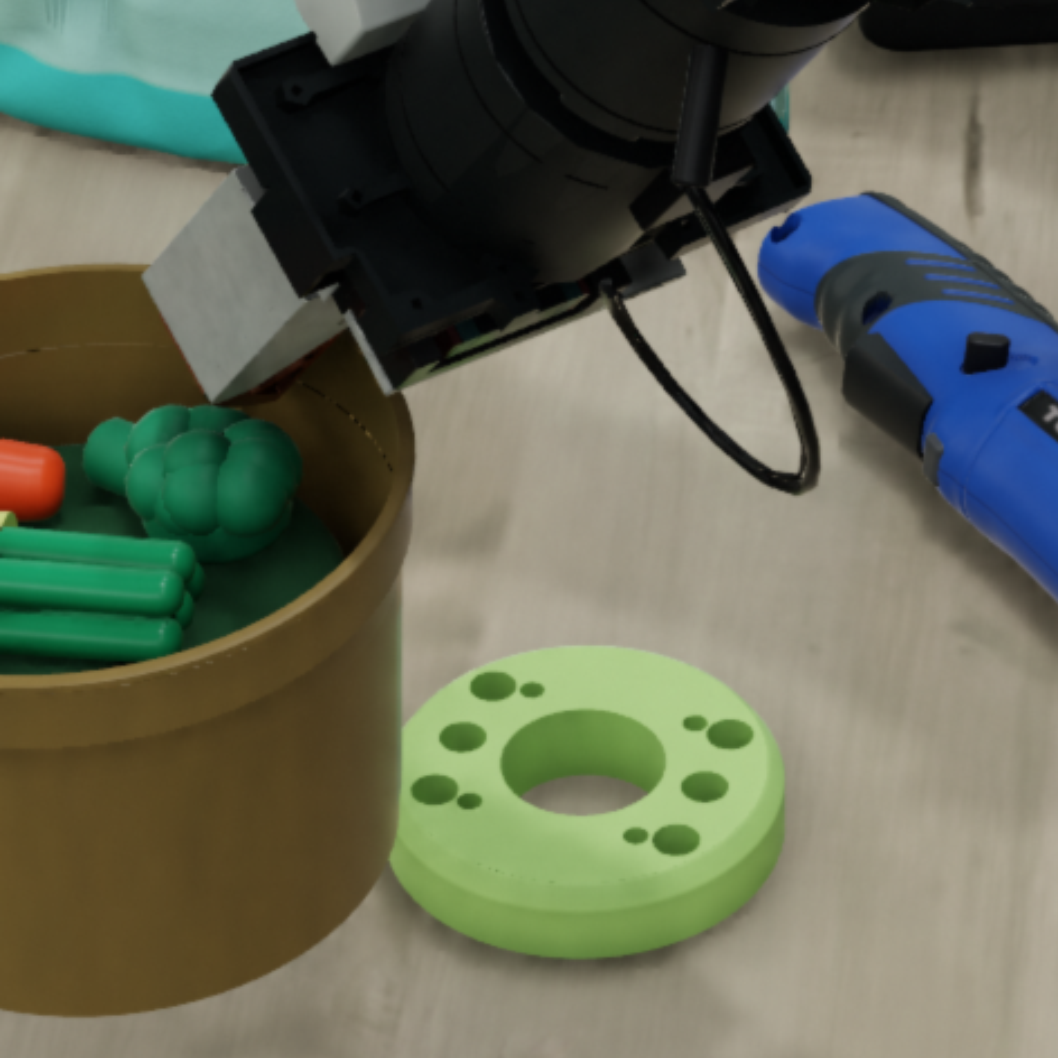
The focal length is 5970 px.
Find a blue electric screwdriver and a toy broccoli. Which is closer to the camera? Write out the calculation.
Blue electric screwdriver: at (947, 362), depth: about 143.5 cm
Toy broccoli: at (184, 487), depth: about 117.2 cm
Compare the depths: 117.2 < 143.5
Closer to the camera: toy broccoli
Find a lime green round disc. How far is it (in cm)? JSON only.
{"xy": [449, 817], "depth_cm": 132.8}
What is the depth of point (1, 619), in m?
1.159
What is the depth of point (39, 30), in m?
1.561
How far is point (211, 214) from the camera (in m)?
1.120
